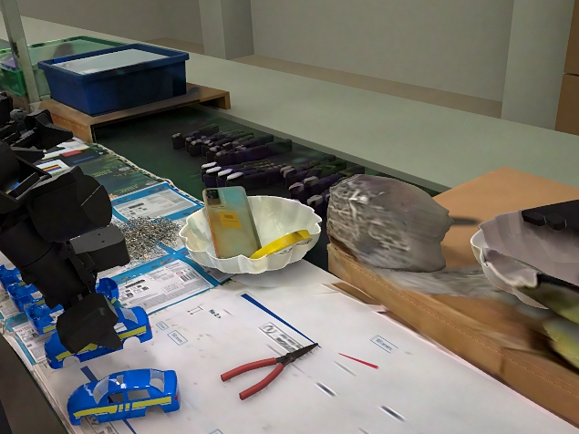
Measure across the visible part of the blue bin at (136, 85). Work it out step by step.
Real size ≈ 41.7 cm
Edges: (50, 92), (185, 66)
Size in pixels = √((185 - 50)² + (92 - 66)²) = 137 px
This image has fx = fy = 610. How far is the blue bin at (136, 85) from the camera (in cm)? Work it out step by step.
Distance = focal length × real size / size in pixels = 610 × 41.7 / 137 = 185.7 cm
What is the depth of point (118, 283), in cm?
97.3
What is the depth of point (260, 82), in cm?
209.2
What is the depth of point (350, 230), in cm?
87.5
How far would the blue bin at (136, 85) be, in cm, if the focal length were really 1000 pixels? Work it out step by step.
Distance = focal length × real size / size in pixels = 1000 × 41.7 / 137 = 304.4 cm
